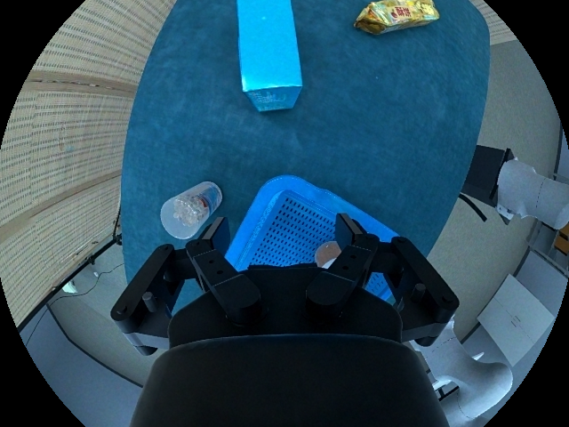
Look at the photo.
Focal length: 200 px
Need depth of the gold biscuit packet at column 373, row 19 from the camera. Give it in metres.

0.181

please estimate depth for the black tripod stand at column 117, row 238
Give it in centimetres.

74.0

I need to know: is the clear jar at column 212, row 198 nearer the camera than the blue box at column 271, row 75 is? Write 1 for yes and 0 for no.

0

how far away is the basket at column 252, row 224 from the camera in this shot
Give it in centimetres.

23.7

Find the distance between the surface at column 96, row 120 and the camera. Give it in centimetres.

52.6

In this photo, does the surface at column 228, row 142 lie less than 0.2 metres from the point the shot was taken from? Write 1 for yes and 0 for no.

0

